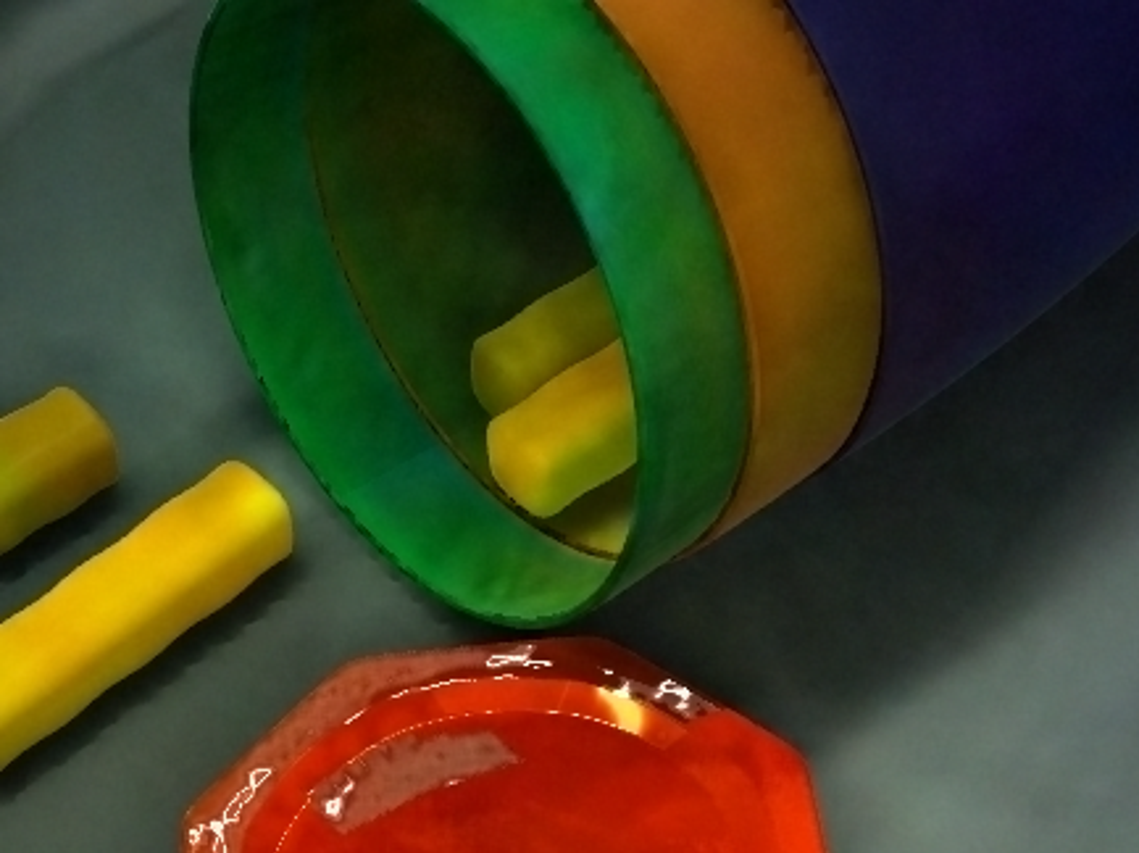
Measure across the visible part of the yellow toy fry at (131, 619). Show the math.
Real size ≈ 1.3 cm
Edges: (88, 560), (157, 655)
Apparent size = sqrt((157 - 88)^2 + (655 - 560)^2) = 117 px
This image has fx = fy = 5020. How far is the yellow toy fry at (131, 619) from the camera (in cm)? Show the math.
Distance from the camera = focal length * real size / apparent size = 5020 * 1.3 / 117 = 55.8 cm
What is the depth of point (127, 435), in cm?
57.2
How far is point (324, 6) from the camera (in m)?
0.553
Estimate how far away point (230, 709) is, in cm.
54.9
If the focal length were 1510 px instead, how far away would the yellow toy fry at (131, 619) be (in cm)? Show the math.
Distance from the camera = focal length * real size / apparent size = 1510 * 1.3 / 117 = 16.8 cm
